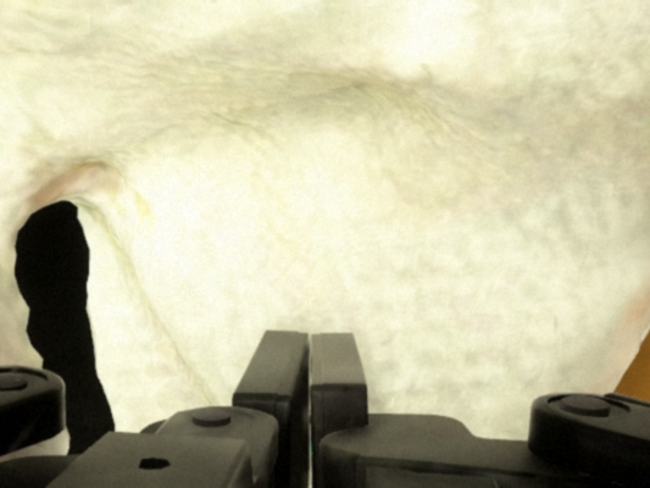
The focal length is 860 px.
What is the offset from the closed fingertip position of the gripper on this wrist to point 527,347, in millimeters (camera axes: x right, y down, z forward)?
(39, -4, 21)

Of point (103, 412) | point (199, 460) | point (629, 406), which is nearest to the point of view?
point (199, 460)

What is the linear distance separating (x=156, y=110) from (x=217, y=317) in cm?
3.9

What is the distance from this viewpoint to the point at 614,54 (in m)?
0.147

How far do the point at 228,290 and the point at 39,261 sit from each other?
0.058 m

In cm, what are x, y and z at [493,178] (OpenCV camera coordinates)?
(3.1, -1.2, 15.9)

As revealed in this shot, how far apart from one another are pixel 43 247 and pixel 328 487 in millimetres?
122

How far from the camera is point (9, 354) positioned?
14.4 centimetres

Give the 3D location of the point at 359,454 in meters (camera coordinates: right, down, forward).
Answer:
(0.003, 0.021, 0.087)

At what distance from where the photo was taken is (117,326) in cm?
17.8

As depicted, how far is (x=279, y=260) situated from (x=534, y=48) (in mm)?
58

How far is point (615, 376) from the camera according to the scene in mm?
169

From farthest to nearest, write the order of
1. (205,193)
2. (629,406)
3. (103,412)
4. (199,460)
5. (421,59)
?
1. (103,412)
2. (205,193)
3. (421,59)
4. (629,406)
5. (199,460)

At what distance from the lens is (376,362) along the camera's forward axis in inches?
6.23

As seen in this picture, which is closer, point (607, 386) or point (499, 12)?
point (499, 12)

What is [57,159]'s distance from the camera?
15.1 centimetres

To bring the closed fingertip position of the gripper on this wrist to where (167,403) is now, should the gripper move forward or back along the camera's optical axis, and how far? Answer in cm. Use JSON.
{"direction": "forward", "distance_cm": 3.7}

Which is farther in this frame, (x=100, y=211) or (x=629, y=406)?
(x=100, y=211)

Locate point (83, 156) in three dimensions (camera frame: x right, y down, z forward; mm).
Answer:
(-43, -15, 151)

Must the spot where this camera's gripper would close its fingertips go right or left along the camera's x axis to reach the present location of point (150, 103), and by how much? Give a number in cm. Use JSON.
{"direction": "left", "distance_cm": 2.7}

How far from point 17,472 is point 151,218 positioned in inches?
3.00

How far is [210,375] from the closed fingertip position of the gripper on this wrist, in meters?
0.029

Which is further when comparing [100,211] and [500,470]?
[100,211]

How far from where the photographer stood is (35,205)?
6.31 inches

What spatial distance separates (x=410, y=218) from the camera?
0.532 ft

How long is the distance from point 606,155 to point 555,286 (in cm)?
2.6

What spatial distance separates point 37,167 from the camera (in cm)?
15.1
